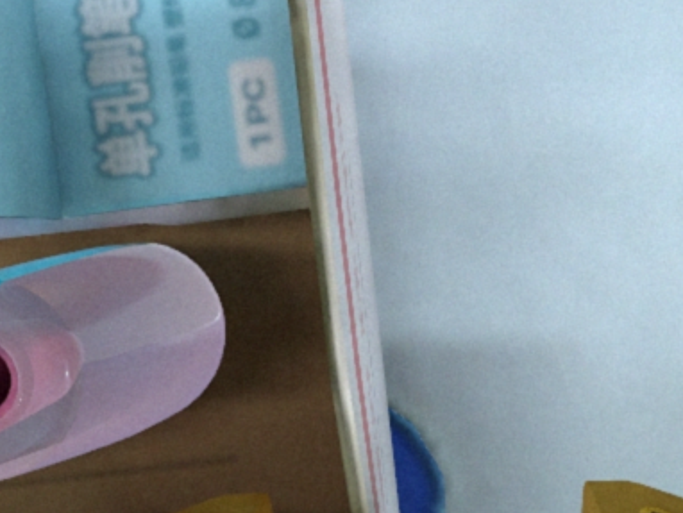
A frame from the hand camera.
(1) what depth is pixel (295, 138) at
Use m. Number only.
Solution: 0.115
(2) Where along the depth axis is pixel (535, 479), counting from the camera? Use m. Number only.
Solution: 0.175
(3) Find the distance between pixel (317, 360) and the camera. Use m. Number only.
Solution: 0.172
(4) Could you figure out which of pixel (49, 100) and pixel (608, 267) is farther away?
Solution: pixel (608, 267)
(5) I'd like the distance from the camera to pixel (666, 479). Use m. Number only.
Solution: 0.173
